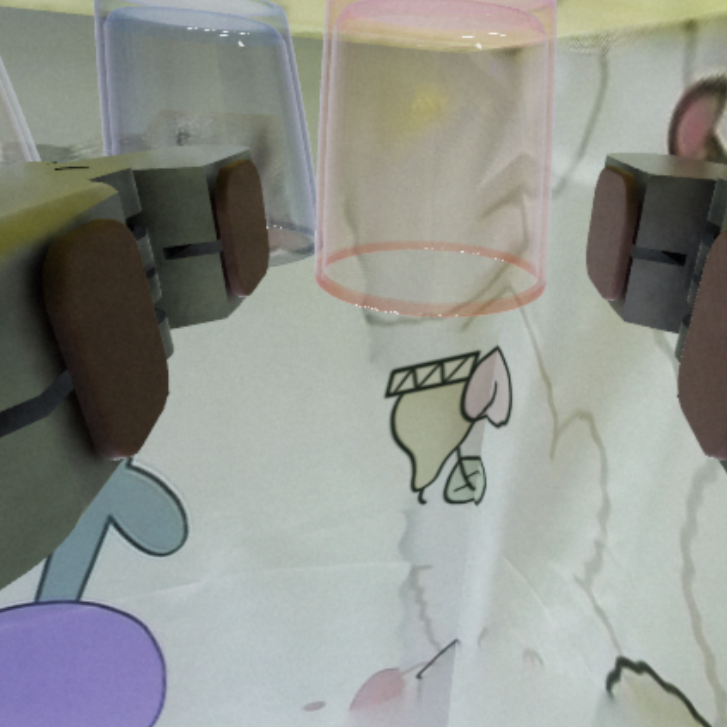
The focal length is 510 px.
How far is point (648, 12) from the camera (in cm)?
16.6
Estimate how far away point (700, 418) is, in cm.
7.4
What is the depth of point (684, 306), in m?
0.111
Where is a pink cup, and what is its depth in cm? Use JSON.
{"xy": [390, 143], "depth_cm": 13.6}
